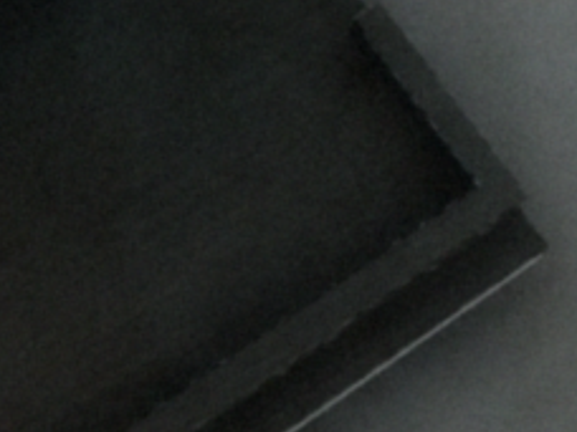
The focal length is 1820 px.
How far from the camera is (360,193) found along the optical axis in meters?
0.209

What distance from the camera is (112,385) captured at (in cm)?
20.1

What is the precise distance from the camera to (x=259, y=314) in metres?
0.204

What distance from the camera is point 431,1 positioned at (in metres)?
0.241

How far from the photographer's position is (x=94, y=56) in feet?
0.690

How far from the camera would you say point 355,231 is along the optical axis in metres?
0.207

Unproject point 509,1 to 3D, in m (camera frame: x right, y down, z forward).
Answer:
(0.029, -0.029, 0.242)

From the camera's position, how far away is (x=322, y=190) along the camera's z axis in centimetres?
20.8

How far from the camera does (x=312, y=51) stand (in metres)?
0.212

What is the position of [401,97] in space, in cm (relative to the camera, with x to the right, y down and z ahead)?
(1.3, -1.4, 21.0)

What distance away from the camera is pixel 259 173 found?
0.683 ft
